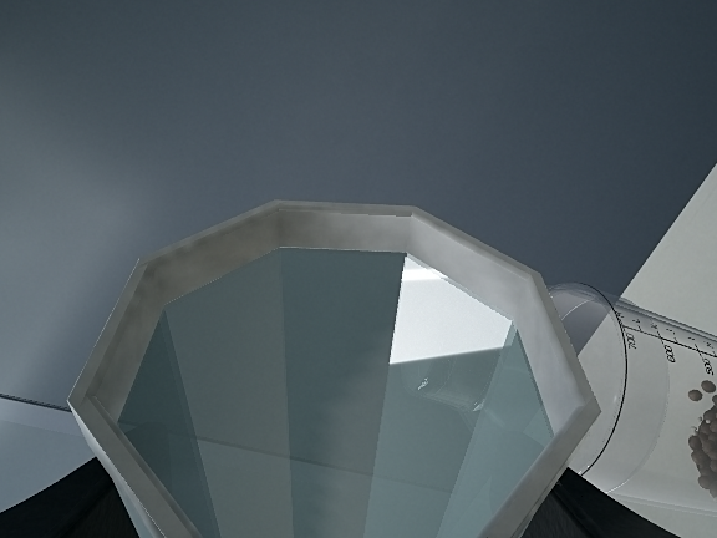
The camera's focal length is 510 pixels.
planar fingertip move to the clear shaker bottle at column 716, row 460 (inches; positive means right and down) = 5.8, 1.9
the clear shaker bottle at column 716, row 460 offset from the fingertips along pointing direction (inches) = 2.1
